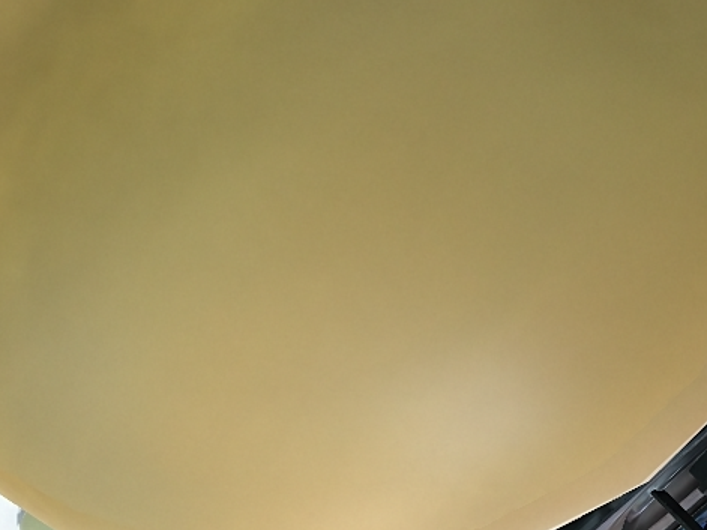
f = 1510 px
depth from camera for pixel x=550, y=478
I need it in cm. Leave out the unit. 8.1
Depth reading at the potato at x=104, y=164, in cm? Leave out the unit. 6.8
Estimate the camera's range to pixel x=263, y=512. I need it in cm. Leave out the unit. 7.9
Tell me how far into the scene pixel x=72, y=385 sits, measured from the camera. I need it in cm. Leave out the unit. 7.3
